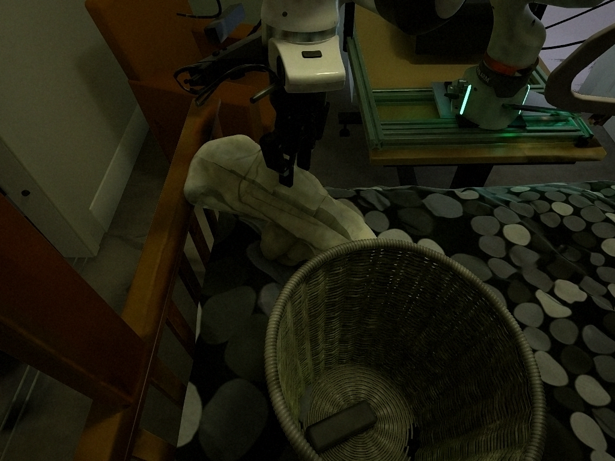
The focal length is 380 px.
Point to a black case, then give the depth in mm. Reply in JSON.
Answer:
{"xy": [355, 424], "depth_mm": 557}

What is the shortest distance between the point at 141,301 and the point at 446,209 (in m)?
0.638

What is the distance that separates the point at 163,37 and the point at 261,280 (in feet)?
4.298

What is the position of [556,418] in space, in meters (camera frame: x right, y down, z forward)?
(0.378, 0.286, 0.580)

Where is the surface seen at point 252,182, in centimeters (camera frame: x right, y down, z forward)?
(-9.4, -8.1, 65.0)

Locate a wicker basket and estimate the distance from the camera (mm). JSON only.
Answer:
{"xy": [305, 296], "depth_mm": 471}

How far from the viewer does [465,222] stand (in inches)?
32.25

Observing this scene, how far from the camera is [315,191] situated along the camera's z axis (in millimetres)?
646

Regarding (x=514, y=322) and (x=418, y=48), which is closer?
(x=514, y=322)

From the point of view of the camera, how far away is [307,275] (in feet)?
1.436

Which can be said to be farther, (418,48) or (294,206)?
(418,48)

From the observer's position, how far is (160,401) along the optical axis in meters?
1.342

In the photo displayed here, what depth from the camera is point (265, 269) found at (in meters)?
0.690

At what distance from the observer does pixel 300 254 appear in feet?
2.269

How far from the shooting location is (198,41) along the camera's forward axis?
1.722m

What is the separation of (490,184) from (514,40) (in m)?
1.247

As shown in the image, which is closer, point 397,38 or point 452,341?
point 452,341

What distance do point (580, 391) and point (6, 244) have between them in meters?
0.785

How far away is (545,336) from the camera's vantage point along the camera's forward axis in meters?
0.666
